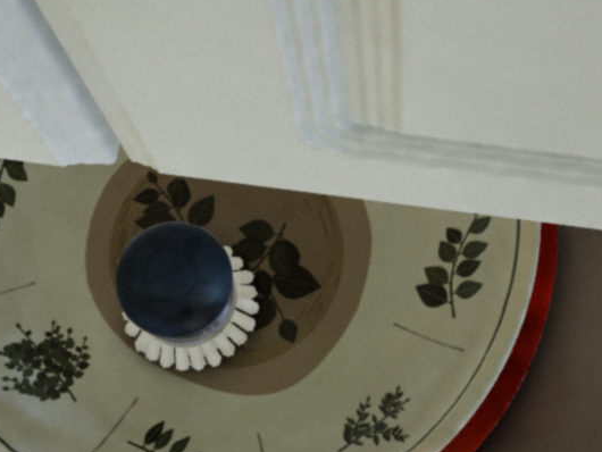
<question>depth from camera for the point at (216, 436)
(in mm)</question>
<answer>It's roughly 855 millimetres from the lens.</answer>
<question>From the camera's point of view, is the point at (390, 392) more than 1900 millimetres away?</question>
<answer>Nope</answer>
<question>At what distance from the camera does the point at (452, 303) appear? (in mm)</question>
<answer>I'd say 855 millimetres.</answer>
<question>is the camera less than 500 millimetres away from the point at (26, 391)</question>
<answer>Nope</answer>
